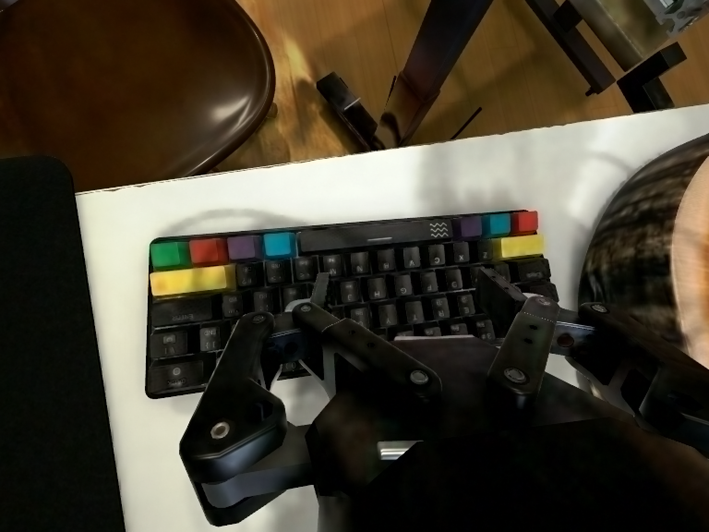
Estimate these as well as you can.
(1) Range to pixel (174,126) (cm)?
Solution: 47 centimeters
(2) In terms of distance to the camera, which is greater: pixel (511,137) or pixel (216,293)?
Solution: Pixel (511,137)
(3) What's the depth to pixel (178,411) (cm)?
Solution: 19 centimeters
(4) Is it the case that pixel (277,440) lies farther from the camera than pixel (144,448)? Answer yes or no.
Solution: No
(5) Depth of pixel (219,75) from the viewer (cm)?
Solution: 49 centimeters
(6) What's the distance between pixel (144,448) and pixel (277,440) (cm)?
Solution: 19 centimeters
